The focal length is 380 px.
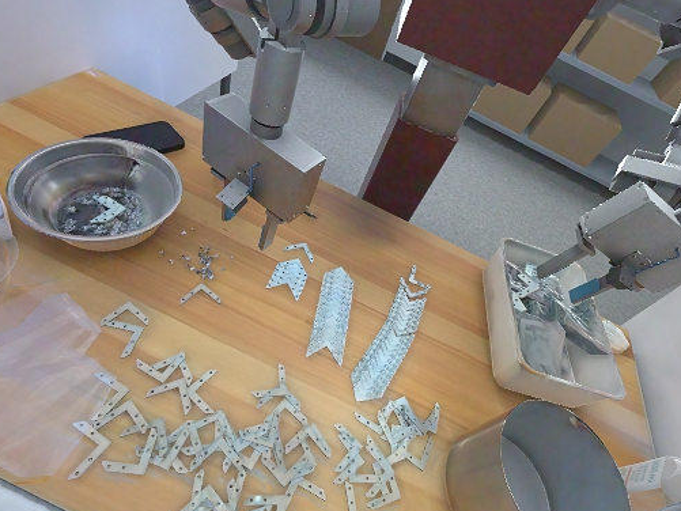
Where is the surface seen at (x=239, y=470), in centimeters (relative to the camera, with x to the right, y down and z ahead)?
(-10.8, 23.2, 41.5)

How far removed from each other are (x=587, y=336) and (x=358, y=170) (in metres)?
1.608

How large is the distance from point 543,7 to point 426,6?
179mm

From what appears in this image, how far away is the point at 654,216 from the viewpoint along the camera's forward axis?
1.433ft

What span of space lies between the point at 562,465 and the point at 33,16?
1.037 metres

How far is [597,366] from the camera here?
1.917ft

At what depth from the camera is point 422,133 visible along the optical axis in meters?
0.778

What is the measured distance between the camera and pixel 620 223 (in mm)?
455

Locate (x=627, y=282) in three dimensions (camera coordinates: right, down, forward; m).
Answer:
(0.371, 0.034, 0.479)

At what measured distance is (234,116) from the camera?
1.392 ft

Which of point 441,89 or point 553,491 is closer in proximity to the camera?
point 553,491

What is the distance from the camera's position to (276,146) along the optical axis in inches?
16.33

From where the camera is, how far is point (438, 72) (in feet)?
2.270

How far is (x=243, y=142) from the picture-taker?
42.5 cm

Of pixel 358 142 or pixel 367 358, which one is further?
pixel 358 142

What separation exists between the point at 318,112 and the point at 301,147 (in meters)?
2.027

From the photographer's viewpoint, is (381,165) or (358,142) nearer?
(381,165)
